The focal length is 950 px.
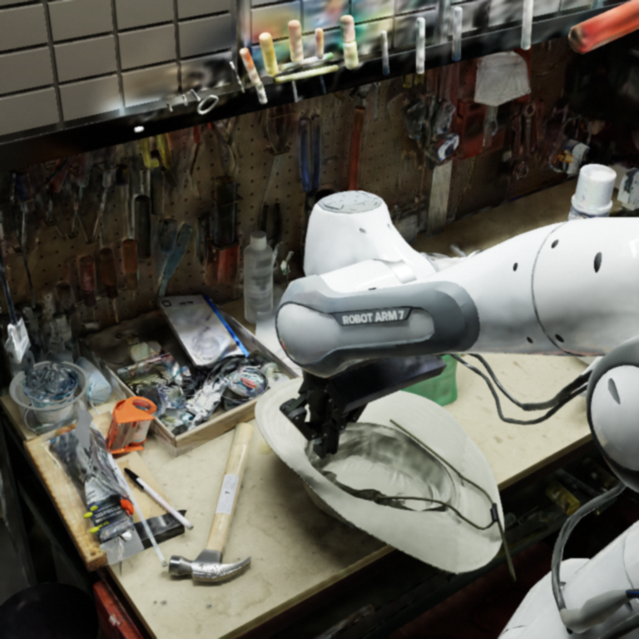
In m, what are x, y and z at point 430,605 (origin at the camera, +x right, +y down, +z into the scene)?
(0.170, 0.437, 1.458)

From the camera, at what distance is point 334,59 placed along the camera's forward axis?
4.218 ft

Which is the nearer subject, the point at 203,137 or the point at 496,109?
the point at 203,137

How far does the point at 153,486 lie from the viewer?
1.35 meters

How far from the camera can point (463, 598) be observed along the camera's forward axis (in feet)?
5.93

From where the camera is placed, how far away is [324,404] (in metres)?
1.13

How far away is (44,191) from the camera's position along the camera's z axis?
1.43 meters

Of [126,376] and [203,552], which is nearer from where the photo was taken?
[203,552]

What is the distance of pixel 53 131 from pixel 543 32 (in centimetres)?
79.6

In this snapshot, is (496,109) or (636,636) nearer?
(636,636)

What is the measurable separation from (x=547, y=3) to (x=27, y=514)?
120.8 centimetres

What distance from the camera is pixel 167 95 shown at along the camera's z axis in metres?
1.17

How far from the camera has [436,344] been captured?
79.5 cm

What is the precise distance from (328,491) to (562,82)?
1.20 m

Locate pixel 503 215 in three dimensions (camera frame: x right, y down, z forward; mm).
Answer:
(399, -226, 2067)

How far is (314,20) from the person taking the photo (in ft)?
4.05

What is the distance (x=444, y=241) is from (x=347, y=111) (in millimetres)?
392
